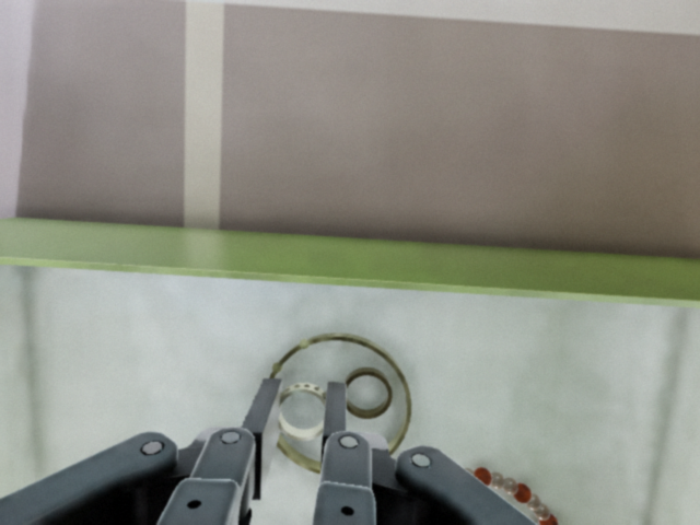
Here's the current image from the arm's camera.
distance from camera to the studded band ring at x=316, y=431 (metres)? 0.155 m
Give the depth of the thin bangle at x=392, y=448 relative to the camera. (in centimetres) 17.2 cm
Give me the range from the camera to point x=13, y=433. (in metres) 0.171 m
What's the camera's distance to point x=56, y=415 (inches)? 7.0 in
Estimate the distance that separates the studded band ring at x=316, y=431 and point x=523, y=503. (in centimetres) 9.4 cm
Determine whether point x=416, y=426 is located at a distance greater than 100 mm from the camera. yep
